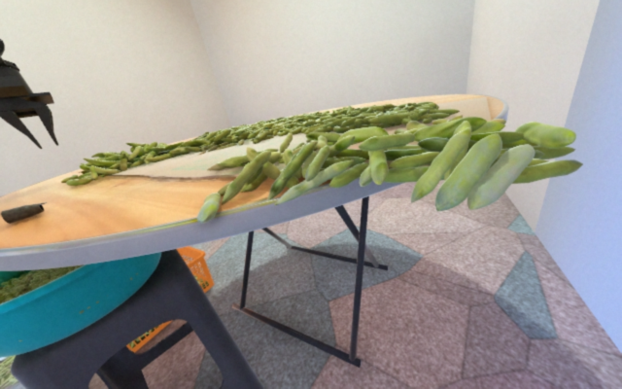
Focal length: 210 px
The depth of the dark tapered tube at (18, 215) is 9.2 inches.
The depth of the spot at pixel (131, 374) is 26.7 inches.
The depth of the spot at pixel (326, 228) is 57.4 inches.
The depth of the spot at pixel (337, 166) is 6.1 inches.
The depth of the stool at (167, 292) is 17.5 inches.
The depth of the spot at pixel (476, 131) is 6.6 inches.
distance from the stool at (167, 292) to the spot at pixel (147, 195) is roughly 12.3 inches
